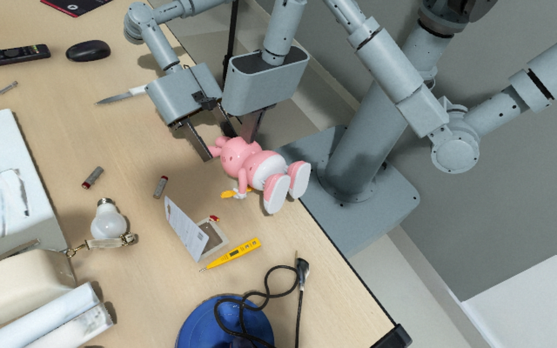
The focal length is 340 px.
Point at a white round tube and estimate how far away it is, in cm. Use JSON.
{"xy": [96, 318], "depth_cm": 47.9}
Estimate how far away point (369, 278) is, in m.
1.494
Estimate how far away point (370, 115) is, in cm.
103.8
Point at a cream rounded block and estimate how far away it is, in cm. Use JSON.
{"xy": [25, 284], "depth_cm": 45.6}
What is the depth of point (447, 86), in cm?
118.2
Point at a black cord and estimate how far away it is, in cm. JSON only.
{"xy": [304, 268], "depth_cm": 60.8}
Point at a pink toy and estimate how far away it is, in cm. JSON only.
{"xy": [263, 173], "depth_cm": 62.8}
